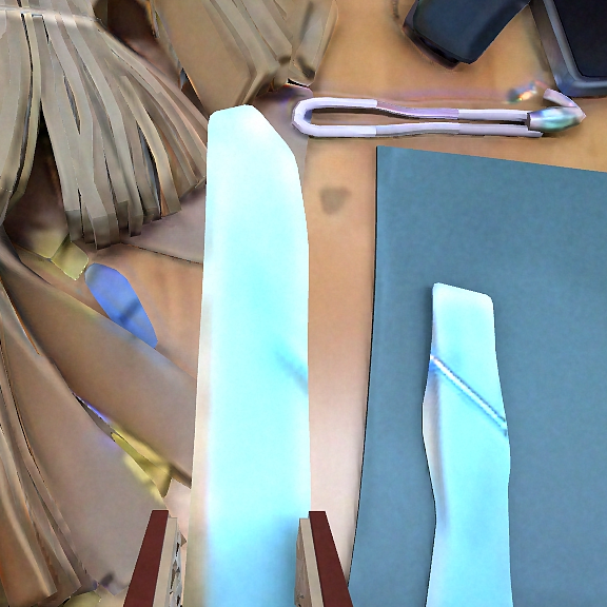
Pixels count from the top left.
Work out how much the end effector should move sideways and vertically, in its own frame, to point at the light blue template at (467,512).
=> Right 0.087 m, down 0.057 m
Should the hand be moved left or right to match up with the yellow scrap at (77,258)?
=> Left
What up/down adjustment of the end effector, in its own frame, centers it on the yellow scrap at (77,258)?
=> Up 0.025 m
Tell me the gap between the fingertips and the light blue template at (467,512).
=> 0.137 m
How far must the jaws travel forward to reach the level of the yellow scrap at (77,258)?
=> 0.155 m
